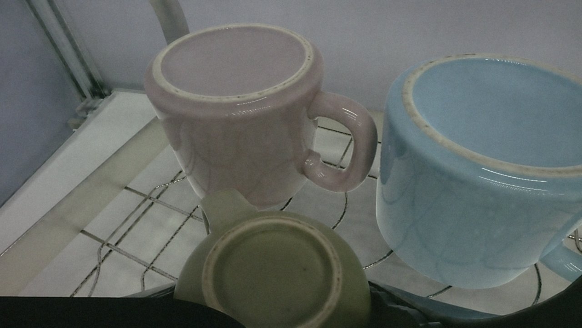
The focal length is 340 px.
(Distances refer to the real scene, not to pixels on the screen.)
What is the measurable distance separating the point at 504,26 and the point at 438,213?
25.6 cm

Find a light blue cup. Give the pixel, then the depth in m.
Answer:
(516,141), 0.140 m

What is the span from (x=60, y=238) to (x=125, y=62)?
29.7cm

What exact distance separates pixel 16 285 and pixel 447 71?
0.878ft

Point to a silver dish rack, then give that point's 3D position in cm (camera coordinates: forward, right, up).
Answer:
[60,230], at (21.5, -14.4, -4.1)

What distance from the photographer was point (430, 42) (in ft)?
1.11

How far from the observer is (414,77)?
0.17 m

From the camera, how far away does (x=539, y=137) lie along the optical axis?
0.462ft

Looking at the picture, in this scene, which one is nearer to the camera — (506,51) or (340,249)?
(340,249)

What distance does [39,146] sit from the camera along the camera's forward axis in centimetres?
42.7

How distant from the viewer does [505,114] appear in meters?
0.15

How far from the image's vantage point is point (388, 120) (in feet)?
0.52

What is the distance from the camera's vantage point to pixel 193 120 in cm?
16.8

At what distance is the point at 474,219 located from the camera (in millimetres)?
140

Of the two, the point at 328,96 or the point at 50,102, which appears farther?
the point at 50,102

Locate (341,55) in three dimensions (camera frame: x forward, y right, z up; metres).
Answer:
(0.370, 0.055, 0.117)

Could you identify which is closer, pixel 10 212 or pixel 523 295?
pixel 523 295

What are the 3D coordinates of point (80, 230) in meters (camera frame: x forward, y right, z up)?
(0.228, -0.140, -0.044)

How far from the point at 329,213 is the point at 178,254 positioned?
0.414 feet

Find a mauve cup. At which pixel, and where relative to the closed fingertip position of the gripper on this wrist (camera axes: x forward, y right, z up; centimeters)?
[204,94], offset (4.6, -3.8, 7.6)
